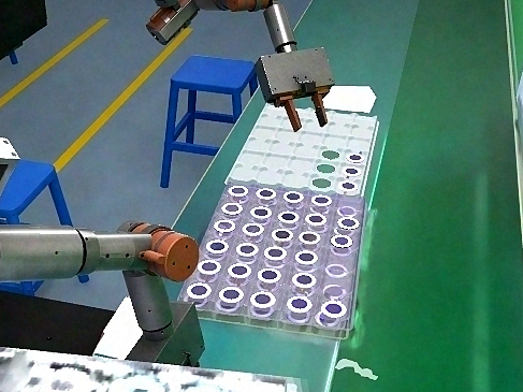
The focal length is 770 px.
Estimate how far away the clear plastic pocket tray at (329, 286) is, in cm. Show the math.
Real size ≈ 30.4 cm
Edges: (201, 243), (360, 264)
Size in pixels = sqrt((360 - 201)^2 + (264 - 243)^2) = 160 px
Depth = focal length * real size / size in pixels = 770 * 30.4 / 160 = 146.3 cm
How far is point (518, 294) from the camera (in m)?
1.406
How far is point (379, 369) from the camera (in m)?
1.235
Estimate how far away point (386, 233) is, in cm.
156.4
